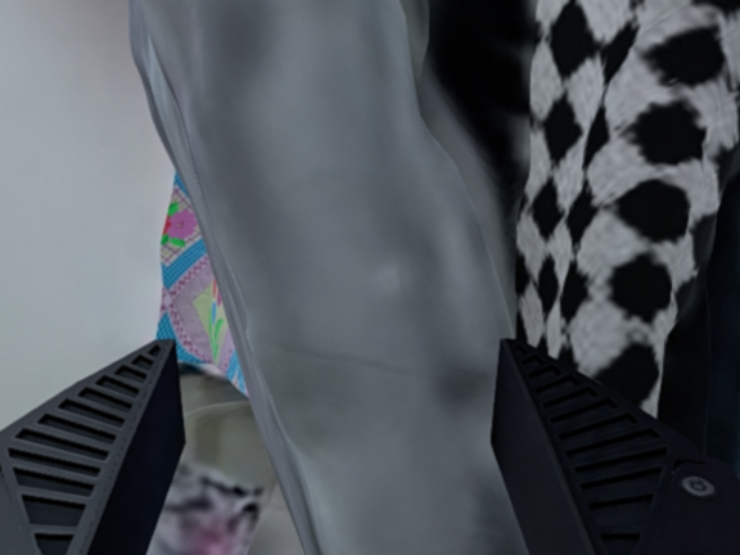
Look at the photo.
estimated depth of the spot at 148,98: 294 mm
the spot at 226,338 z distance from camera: 1295 mm
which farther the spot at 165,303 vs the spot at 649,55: the spot at 165,303
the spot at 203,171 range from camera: 142 mm
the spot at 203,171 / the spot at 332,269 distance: 32 mm
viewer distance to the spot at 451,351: 165 mm
